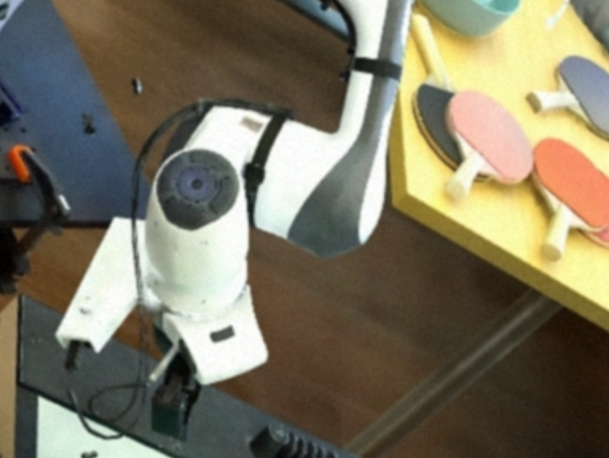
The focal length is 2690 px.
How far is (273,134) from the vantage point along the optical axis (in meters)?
2.274

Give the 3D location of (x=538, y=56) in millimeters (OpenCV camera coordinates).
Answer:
(330, -243, 3815)

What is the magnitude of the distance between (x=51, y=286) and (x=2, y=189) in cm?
129.7

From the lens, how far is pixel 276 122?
228.4 centimetres

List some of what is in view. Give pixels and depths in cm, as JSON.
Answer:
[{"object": "orange-red paddle", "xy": [573, 181], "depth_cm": 360.1}]

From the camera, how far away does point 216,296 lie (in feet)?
7.481

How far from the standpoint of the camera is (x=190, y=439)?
8.575 ft

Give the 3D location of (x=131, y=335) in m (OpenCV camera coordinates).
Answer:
(-0.265, 0.164, 4.128)

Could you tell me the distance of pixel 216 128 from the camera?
7.444 feet

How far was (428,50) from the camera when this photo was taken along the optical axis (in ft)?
11.756

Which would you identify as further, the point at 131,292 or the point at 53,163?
the point at 53,163

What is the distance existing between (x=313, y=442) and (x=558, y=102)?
3.678ft

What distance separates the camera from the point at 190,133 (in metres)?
2.284

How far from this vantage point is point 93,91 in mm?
2999

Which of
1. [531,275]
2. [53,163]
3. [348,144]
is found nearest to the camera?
[348,144]

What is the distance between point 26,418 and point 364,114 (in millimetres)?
465

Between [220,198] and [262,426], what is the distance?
21.60 inches
